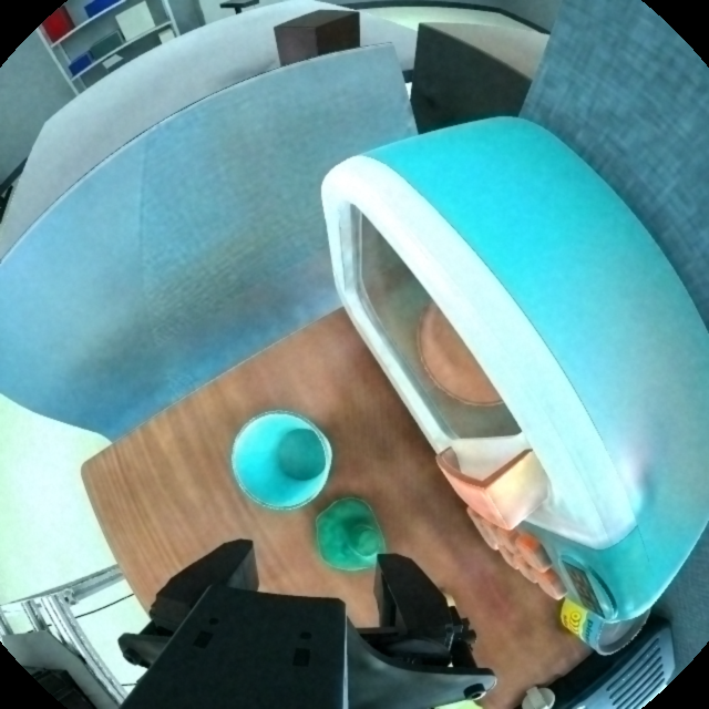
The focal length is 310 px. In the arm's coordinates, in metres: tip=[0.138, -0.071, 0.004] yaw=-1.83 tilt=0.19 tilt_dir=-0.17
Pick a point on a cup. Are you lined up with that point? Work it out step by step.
Cup: pixel (300, 460)
Where the gripper would land: (330, 532)
Gap right in the picture ≈ -0.023 m
Gap up in the picture ≈ 0.044 m
Picture right, in the arm's axes = (cos(yaw), sin(yaw)) = (cos(-1.83), sin(-1.83)) = (-0.256, -0.967)
Picture up, in the arm's axes = (-sin(yaw), cos(yaw)) = (0.967, -0.256)
Move = gap right × picture right + gap up × picture up = -0.023 × (-0.256, -0.967) + 0.044 × (0.967, -0.256) = (0.048, 0.011) m
New position = tip + move = (0.138, -0.071) + (0.048, 0.011) = (0.186, -0.060) m
Length of the move = √(0.048² + 0.011²) = 0.049 m
Lined up (within 0.02 m)? 0.049 ≥ 0.02, so no
